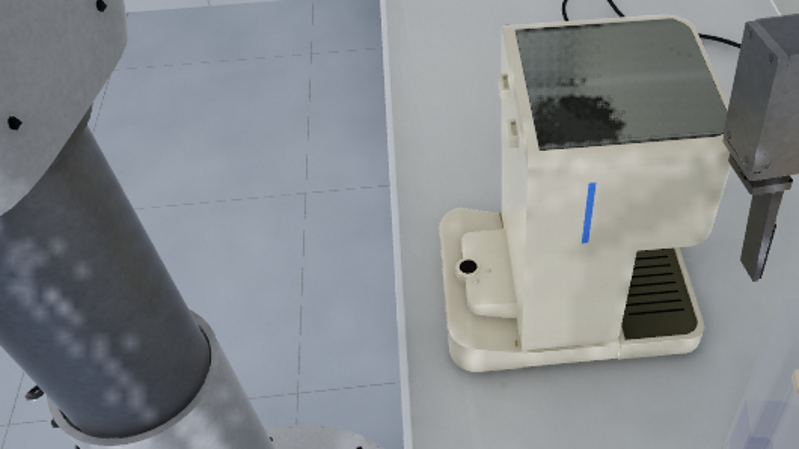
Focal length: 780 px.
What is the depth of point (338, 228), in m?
2.024
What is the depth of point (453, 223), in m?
0.872
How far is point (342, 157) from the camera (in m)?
2.186
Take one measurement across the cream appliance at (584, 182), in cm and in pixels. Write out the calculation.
Physical span ≈ 32.8 cm
Endpoints: (573, 21), (596, 359)
Apparent span = √((596 - 573)² + (359 - 21)²) = 339 px
